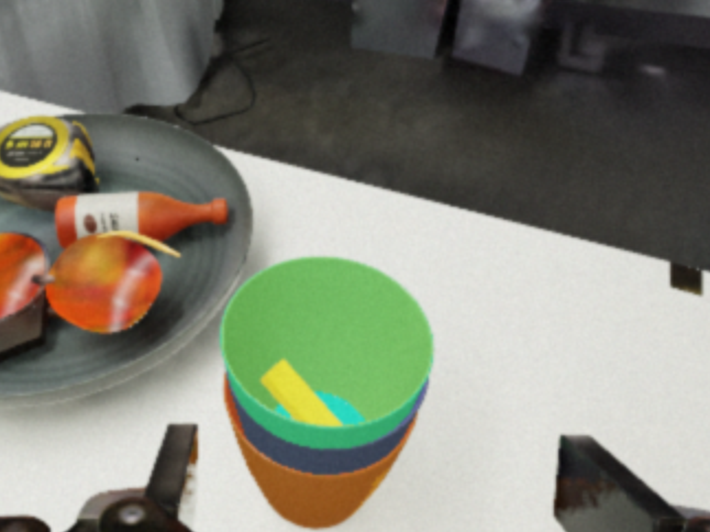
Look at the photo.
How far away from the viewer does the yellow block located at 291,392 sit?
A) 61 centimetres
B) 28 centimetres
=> B)
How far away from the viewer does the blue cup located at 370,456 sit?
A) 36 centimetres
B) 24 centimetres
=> B)
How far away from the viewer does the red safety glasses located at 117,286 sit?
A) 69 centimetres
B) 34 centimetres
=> B)
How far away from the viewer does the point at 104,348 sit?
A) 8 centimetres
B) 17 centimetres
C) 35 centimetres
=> C)
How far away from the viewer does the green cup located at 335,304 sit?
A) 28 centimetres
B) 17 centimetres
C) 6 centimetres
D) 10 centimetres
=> A)
